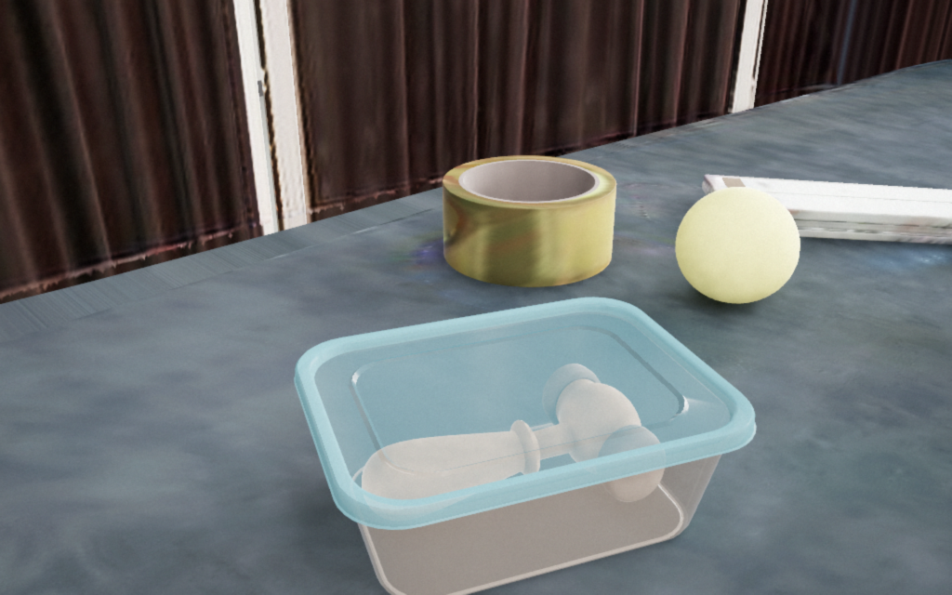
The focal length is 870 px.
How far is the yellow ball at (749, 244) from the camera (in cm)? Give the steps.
Physical span ≈ 7.2 cm
Opposite edges: (676, 244), (800, 244)
Span in pixels = 800 - 676 = 124 px
Depth = focal length * physical span / span in pixels = 870 * 7.2 / 124 = 50.5 cm
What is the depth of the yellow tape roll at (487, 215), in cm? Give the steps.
Physical span ≈ 11.3 cm
Opposite edges: (443, 221), (613, 221)
Span in pixels = 613 - 443 = 170 px
Depth = focal length * physical span / span in pixels = 870 * 11.3 / 170 = 57.8 cm
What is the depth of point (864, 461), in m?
0.39
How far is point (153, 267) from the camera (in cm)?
59.6
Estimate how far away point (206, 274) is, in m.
0.58
